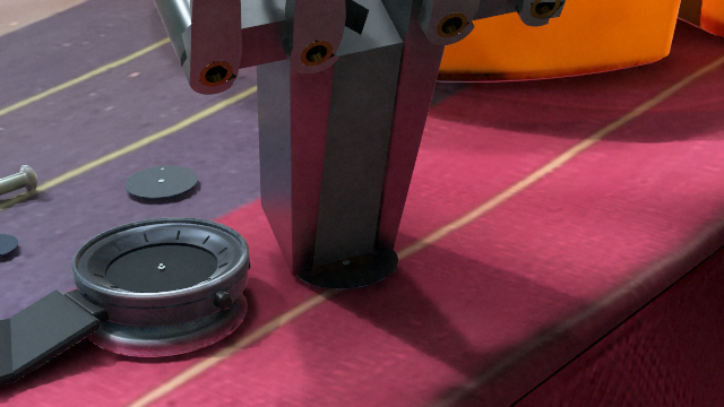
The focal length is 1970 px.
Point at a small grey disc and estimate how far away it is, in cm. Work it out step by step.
Pixel: (156, 188)
Opposite edges: (125, 182), (196, 182)
Size in the image = 196 - 125 = 71 px
Real size ≈ 1.6 cm
Depth = focal length × real size / size in the image = 1970 × 1.6 / 71 = 44.4 cm
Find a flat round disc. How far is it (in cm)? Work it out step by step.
Pixel: (330, 275)
Opposite edges: (308, 283), (398, 261)
Size in the image = √((398 - 308)² + (283 - 261)²) = 93 px
Real size ≈ 1.9 cm
Depth = focal length × real size / size in the image = 1970 × 1.9 / 93 = 40.2 cm
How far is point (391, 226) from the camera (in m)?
0.40
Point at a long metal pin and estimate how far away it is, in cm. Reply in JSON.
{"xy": [31, 184], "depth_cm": 44.4}
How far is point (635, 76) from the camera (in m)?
0.48
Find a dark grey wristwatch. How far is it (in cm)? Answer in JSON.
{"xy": [167, 286], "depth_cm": 38.5}
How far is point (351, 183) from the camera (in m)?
0.39
